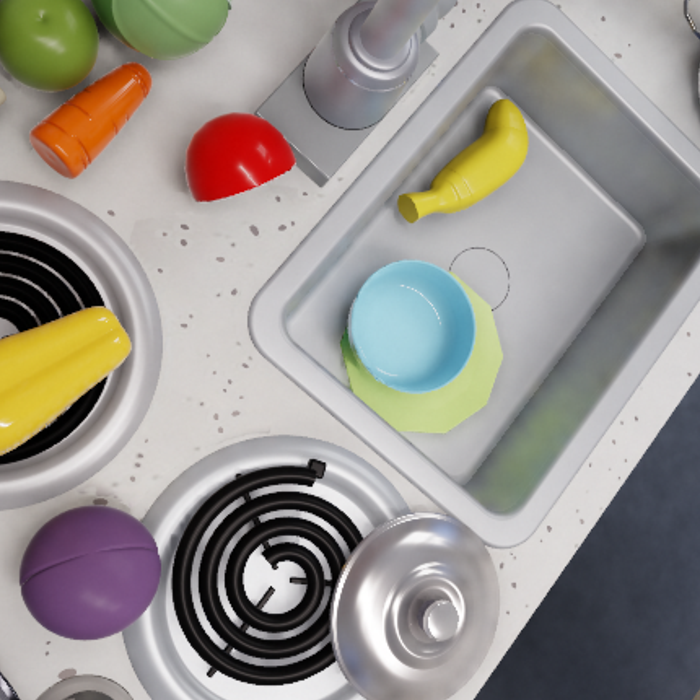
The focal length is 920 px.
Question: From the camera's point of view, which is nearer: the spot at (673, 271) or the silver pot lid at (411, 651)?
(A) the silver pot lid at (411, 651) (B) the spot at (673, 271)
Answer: A

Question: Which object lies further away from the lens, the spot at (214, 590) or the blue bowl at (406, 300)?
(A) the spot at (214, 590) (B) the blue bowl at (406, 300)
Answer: B

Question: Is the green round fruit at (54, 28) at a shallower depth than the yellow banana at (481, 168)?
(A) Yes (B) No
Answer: A

